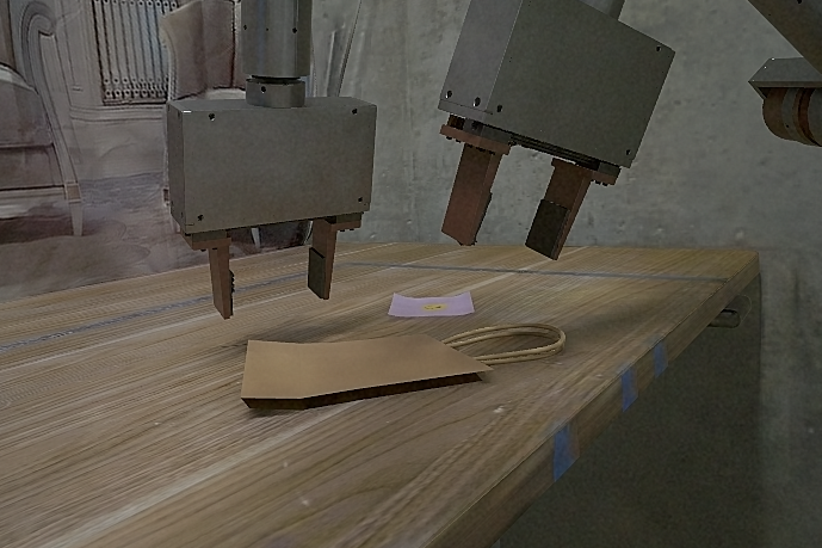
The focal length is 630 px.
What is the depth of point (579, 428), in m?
0.330
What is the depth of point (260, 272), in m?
0.900
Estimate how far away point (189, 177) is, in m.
0.415
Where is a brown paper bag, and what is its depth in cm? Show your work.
Pixel: (402, 358)
Edges: (243, 377), (547, 358)
Size in the image = √((547 - 243)² + (377 - 358)²) = 305 px
Physical size ≈ 19.6 cm
Distance = focal length · physical size / size in the image = 630 · 19.6 / 305 = 40.5 cm
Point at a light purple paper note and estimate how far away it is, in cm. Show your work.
Pixel: (459, 305)
Edges: (391, 304), (472, 303)
Size in the image = √((472 - 391)² + (304 - 303)²) = 81 px
Physical size ≈ 7.6 cm
Distance = focal length · physical size / size in the image = 630 · 7.6 / 81 = 59.1 cm
